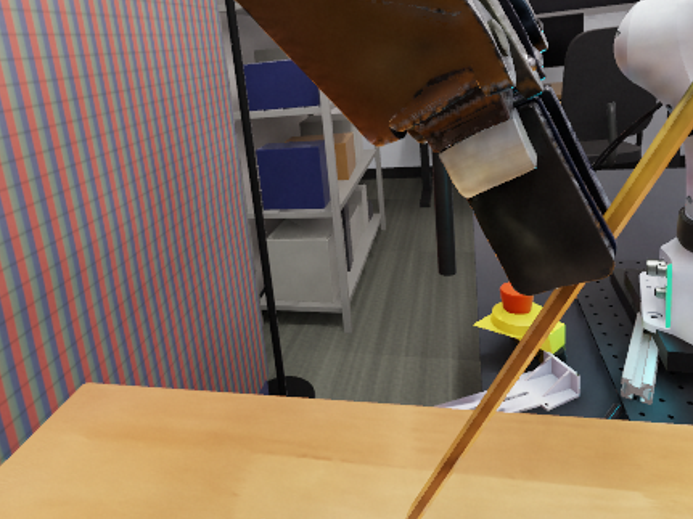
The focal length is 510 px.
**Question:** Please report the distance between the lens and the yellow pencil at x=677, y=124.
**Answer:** 9.8 cm.

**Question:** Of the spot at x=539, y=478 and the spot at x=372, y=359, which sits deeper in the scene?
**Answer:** The spot at x=372, y=359.

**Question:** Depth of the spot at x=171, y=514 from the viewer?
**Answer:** 37.9 cm.

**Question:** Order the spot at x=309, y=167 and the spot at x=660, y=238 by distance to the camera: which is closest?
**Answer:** The spot at x=660, y=238.

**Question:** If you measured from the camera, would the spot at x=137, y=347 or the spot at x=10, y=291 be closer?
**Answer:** The spot at x=10, y=291.

